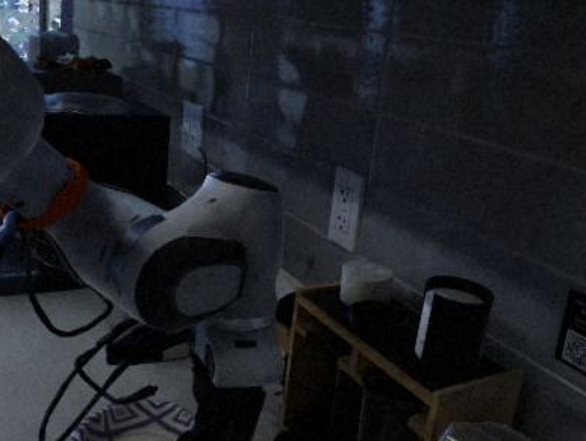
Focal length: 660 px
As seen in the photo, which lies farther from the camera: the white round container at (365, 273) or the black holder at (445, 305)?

I'd go with the white round container.

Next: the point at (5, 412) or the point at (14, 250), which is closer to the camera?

The point at (5, 412) is the nearer one.

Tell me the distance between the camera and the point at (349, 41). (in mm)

922 millimetres or so.

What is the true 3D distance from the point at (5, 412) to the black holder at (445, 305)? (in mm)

Somewhere around 575 millimetres.

